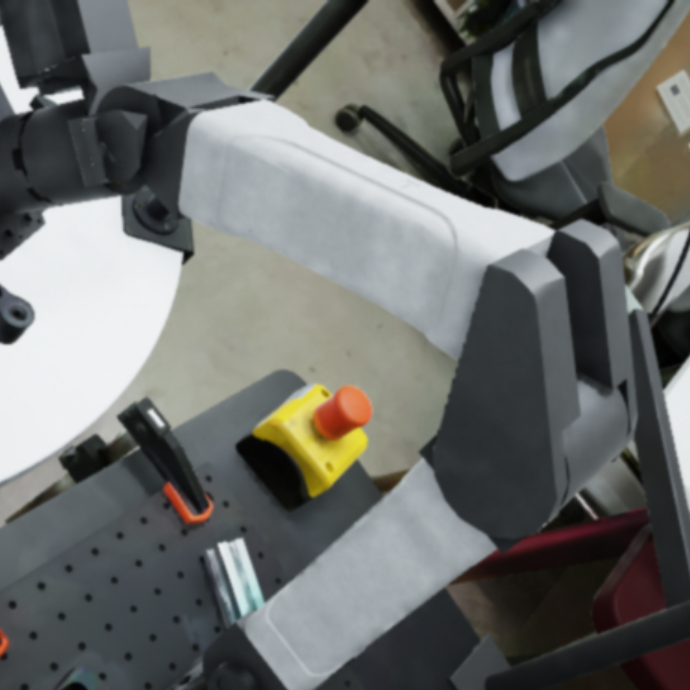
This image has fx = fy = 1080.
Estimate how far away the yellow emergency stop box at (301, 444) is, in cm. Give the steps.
Actual size ≈ 8.5 cm
Edges: (272, 410), (334, 482)
Apparent size = √((334 - 272)² + (482 - 410)²) = 95 px
Depth = focal length · actual size / apparent size = 1080 · 8.5 / 95 = 96.6 cm
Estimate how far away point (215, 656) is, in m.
0.659
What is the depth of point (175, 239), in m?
1.196
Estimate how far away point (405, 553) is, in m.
0.552
